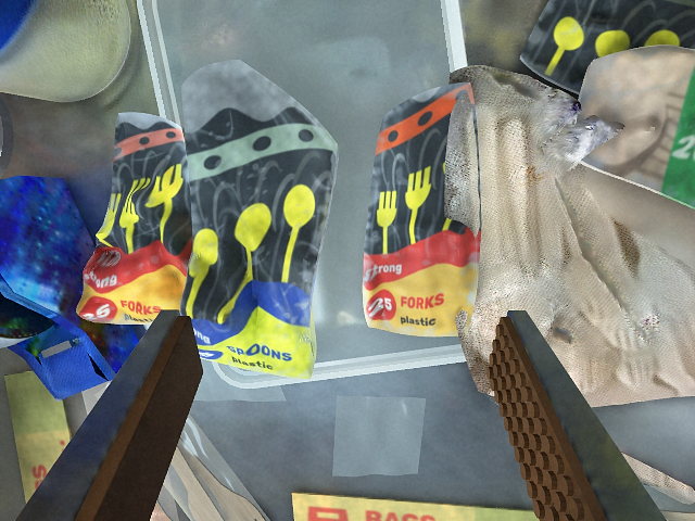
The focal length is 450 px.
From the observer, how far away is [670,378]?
29.4cm

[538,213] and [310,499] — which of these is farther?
[310,499]

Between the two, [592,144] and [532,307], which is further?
[532,307]

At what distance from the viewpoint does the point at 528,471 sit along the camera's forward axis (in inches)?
3.67

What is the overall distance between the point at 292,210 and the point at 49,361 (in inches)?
7.69

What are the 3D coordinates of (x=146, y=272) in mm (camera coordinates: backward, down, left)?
(-290, 8, 129)

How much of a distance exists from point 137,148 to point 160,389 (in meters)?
0.243

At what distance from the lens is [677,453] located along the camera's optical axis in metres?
0.313

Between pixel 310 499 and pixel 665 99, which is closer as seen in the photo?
pixel 665 99

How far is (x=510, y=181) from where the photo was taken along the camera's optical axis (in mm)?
275

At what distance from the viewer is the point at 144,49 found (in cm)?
31.3

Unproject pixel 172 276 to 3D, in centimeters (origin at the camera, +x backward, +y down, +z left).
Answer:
(-29.5, 1.0, 11.5)

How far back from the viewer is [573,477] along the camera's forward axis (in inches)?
2.97

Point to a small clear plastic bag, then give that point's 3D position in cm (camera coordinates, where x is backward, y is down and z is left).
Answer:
(394, 426), at (-32.5, 11.9, -3.4)

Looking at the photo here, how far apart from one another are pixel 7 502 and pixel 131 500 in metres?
0.406

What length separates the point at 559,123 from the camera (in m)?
0.250

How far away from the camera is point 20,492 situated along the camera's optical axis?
0.367 metres

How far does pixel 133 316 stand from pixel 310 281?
0.400 feet
